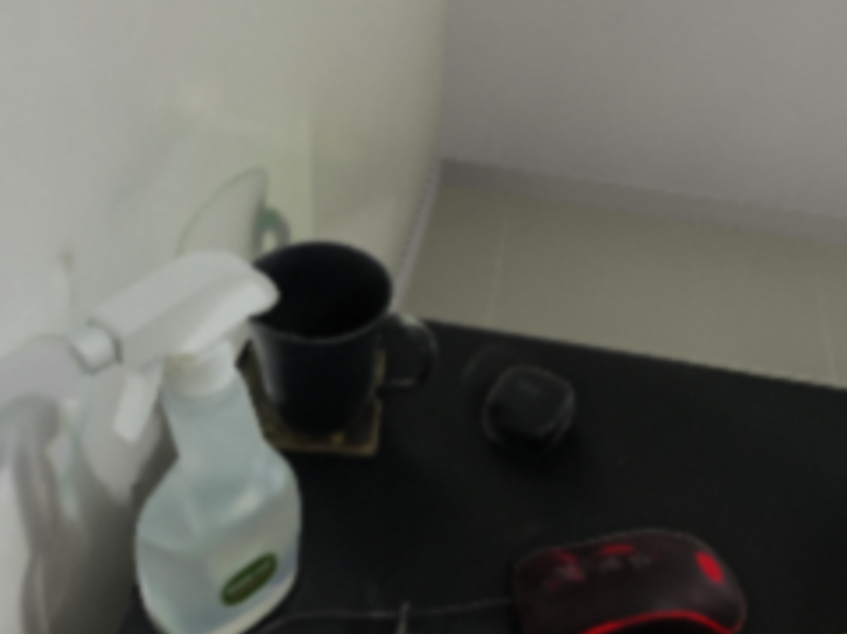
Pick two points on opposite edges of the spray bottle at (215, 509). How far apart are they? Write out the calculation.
Real span ≈ 8.2 cm
Edges: (143, 509), (301, 509)
Span in pixels = 301 - 143 = 158 px
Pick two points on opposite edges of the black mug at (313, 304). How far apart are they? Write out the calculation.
Real span ≈ 11.4 cm
Edges: (280, 246), (367, 400)
Span in pixels = √((367 - 280)² + (400 - 246)²) = 177 px
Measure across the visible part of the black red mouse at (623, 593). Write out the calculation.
Real span ≈ 12.7 cm
Edges: (518, 608), (734, 579)
Span in pixels = √((734 - 518)² + (608 - 579)²) = 218 px
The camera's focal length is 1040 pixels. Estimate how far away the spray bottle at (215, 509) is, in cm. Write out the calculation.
Distance from the camera = focal length · real span / span in pixels = 1040 · 8.2 / 158 = 54.0 cm
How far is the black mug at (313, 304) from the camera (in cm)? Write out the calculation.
Distance from the camera = focal length · real span / span in pixels = 1040 · 11.4 / 177 = 67.0 cm
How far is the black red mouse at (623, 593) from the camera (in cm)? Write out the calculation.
Distance from the camera = focal length · real span / span in pixels = 1040 · 12.7 / 218 = 60.6 cm
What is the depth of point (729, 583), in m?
0.597
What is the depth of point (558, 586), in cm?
57.9
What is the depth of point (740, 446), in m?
0.696
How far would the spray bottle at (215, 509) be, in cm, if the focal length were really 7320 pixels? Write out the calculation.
Distance from the camera = focal length · real span / span in pixels = 7320 · 8.2 / 158 = 379.9 cm
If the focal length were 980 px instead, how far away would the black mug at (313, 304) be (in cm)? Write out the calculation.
Distance from the camera = focal length · real span / span in pixels = 980 · 11.4 / 177 = 63.1 cm
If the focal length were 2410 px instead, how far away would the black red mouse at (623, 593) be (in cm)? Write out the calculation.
Distance from the camera = focal length · real span / span in pixels = 2410 · 12.7 / 218 = 140.4 cm
